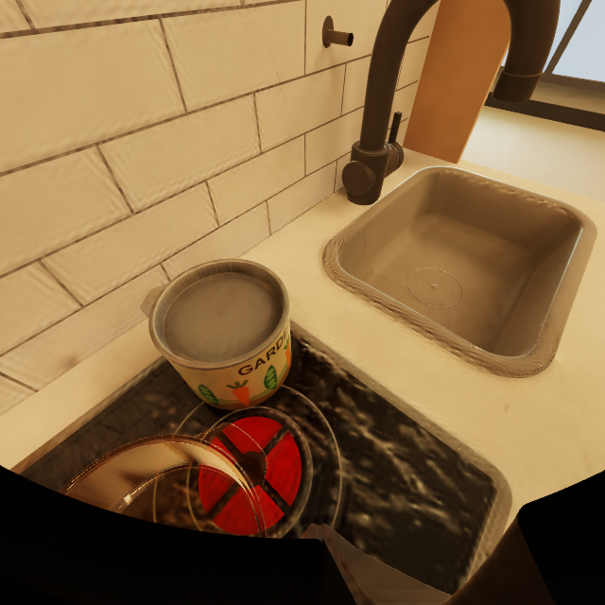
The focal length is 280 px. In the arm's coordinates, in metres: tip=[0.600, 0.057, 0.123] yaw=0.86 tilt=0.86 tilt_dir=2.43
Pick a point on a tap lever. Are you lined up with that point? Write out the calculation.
Tap lever: pixel (395, 124)
Spot straight below the gripper: (313, 533)
Offset right in the image ~ 0.086 m
Offset up in the image ~ 0.310 m
Image right, in the arm's axes = (cos(yaw), sin(yaw)) = (cos(0.86), sin(0.86)) = (0.652, 0.758)
Image up, in the arm's axes = (-sin(yaw), cos(yaw)) = (-0.758, 0.652)
Move = offset right * image right + offset up * image up = 0.086 * (0.652, 0.758) + 0.310 * (-0.758, 0.652) = (-0.179, 0.267) m
Target = tip + move = (0.600, 0.057) + (-0.179, 0.267) = (0.421, 0.324) m
Length of the move = sqrt((-0.179)**2 + 0.267**2) = 0.321 m
Lined up (within 0.02 m)? 0.321 >= 0.02, so no
